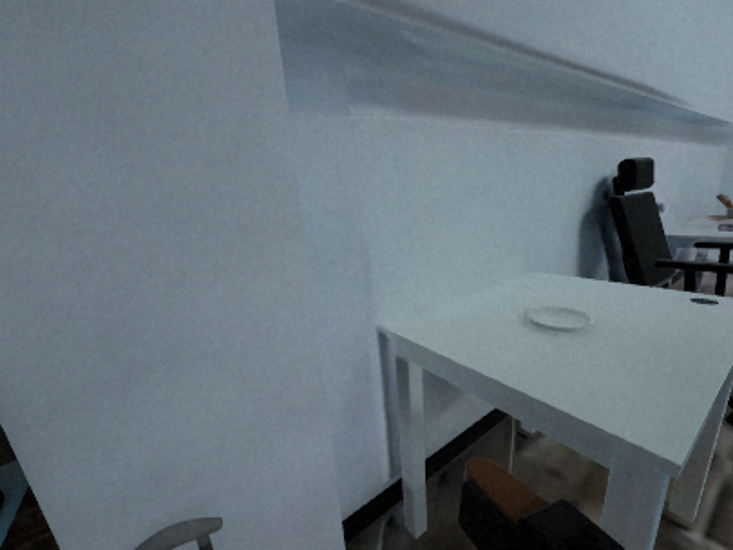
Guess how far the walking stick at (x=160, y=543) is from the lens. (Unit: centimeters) 35.6
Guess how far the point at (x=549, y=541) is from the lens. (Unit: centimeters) 9.0
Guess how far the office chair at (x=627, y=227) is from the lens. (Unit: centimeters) 159.2
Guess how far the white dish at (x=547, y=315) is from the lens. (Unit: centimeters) 84.8
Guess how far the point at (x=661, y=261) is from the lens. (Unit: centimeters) 143.6
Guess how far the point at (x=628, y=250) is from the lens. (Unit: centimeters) 159.4
